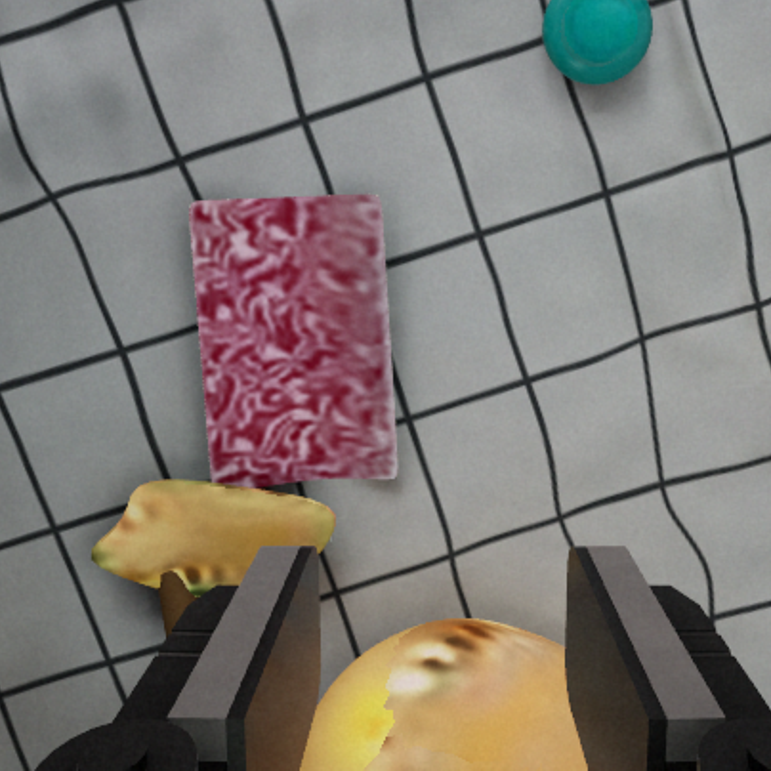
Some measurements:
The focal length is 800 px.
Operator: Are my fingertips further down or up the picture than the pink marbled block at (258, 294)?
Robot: down
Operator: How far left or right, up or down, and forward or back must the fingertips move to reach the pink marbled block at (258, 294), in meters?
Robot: 0.053 metres left, then 0.026 metres up, then 0.140 metres forward
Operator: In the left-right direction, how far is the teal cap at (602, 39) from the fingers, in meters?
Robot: 0.045 metres right
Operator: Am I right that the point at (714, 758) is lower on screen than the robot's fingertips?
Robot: yes
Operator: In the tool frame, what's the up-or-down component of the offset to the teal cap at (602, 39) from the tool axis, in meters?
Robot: 0.097 metres up
